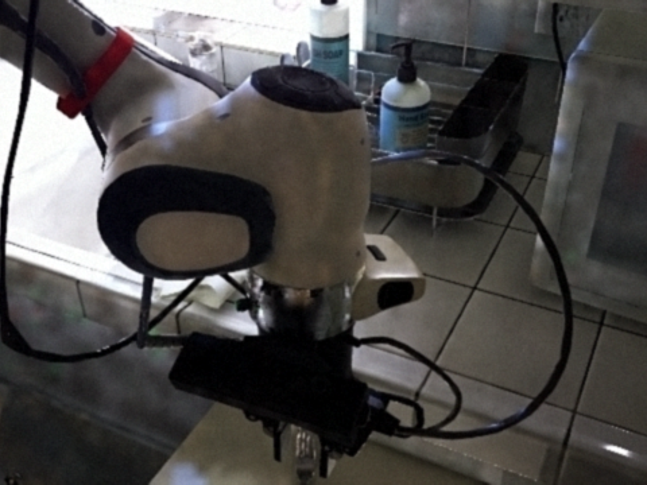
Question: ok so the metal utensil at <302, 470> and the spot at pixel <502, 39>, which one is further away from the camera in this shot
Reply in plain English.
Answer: The farther one is the spot at pixel <502, 39>.

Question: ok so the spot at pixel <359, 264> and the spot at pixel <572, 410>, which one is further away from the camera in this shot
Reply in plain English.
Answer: The farther one is the spot at pixel <572, 410>.

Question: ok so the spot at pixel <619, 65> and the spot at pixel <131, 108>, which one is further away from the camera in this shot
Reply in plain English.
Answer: The farther one is the spot at pixel <619, 65>.

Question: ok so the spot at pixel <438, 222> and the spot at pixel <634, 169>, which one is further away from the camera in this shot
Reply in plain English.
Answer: The farther one is the spot at pixel <438, 222>.

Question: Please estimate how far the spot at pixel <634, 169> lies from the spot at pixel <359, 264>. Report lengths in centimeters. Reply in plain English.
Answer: approx 40.5 centimetres

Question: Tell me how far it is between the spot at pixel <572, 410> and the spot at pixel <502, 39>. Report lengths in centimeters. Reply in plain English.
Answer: It's about 62.6 centimetres.

